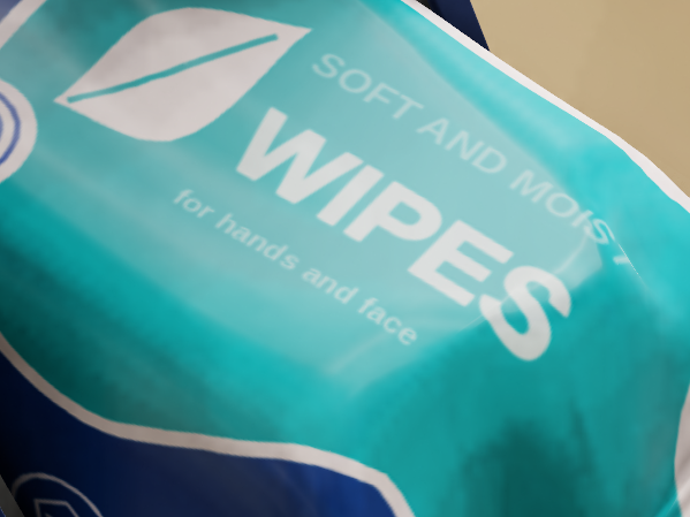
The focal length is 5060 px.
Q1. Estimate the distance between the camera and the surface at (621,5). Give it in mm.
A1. 614

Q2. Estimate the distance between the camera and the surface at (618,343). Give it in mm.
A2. 480

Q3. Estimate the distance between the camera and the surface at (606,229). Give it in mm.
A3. 483

